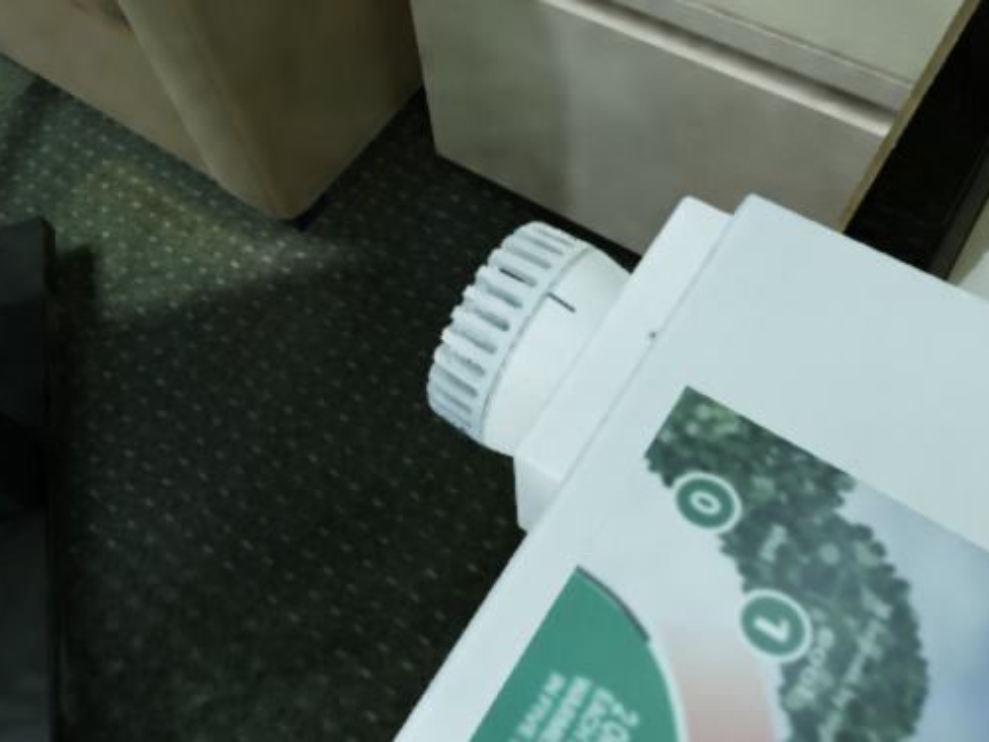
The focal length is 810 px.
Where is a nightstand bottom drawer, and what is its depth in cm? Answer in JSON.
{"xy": [658, 105], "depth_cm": 60.6}
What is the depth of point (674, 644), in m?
0.143
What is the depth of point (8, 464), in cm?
70.3
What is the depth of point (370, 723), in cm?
68.4
